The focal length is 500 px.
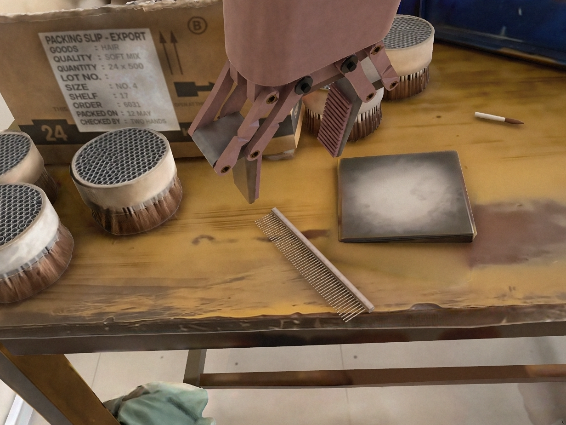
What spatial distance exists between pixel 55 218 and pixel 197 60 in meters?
0.172

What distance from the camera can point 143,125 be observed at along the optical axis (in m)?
0.468

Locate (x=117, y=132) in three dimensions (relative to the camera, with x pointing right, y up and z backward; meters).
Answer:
(-0.150, 0.072, -0.450)

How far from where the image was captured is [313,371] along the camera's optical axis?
1.031m

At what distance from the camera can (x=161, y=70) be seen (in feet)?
1.383

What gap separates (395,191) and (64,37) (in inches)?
11.95

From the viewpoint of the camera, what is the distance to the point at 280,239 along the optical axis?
0.406 meters

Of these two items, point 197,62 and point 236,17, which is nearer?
point 236,17

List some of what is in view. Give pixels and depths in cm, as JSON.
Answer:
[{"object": "metal comb", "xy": [358, 294], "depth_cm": 35.7}, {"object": "grey square plate", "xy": [370, 197], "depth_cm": 42.6}]

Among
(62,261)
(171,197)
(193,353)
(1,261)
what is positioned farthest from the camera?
(193,353)

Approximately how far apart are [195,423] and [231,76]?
23.29 inches

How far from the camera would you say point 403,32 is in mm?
519

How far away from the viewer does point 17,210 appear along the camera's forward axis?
0.384m

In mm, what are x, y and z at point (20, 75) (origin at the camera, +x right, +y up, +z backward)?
(-232, 121, -440)

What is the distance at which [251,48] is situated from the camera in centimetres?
20.5

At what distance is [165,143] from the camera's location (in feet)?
1.415

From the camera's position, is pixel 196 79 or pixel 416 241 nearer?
pixel 416 241

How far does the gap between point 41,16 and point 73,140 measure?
12.9cm
